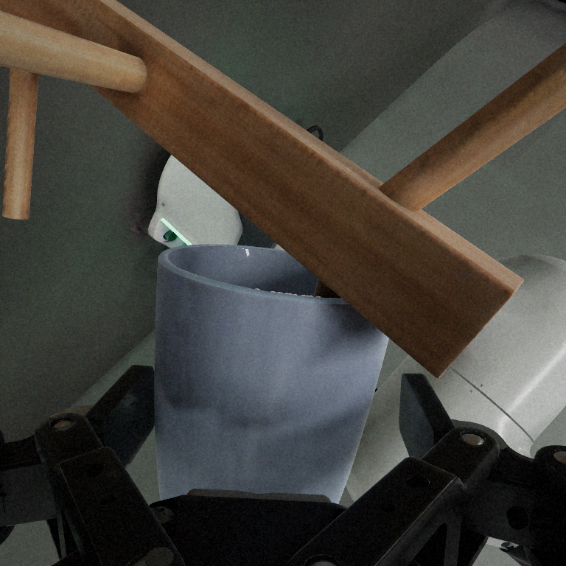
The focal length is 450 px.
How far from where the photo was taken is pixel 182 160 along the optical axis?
12.8 centimetres

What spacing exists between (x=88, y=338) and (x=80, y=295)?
0.271ft

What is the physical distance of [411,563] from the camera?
76 mm

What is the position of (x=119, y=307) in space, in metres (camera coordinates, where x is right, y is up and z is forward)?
(-0.206, -0.031, 0.561)

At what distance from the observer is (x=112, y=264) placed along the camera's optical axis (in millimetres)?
502

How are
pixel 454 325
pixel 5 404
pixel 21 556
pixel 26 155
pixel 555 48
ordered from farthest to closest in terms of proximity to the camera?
pixel 555 48 > pixel 21 556 > pixel 5 404 > pixel 26 155 > pixel 454 325

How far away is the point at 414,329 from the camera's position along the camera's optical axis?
0.097 metres

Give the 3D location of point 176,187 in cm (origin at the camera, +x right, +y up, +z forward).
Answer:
(-10.3, 9.2, 43.1)

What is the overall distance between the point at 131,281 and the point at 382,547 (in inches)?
20.39

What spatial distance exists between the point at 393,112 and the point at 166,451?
0.724m

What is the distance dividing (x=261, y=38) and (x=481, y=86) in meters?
0.453

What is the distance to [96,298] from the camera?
520 mm

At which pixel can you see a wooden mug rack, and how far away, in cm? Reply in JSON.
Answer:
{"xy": [210, 117], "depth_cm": 12.1}

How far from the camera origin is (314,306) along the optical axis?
0.362ft

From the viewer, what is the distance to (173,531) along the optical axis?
8.2cm

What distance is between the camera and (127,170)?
43.2 centimetres

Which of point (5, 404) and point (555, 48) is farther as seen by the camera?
point (555, 48)

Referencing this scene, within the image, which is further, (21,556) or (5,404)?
(21,556)
